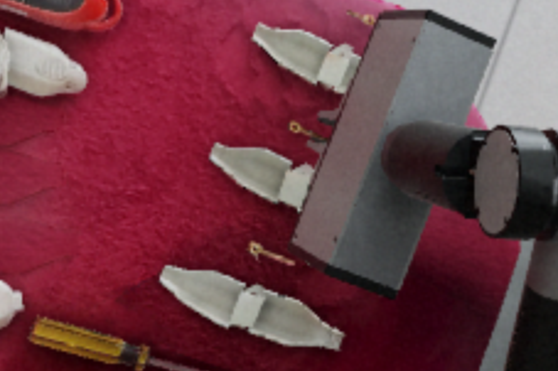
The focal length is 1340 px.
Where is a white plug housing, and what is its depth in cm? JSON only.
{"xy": [271, 320], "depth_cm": 90.1}
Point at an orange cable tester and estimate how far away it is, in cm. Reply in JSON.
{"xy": [70, 8], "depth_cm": 89.2}
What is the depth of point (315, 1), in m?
0.951
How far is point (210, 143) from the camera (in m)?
0.919
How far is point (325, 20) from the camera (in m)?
0.949
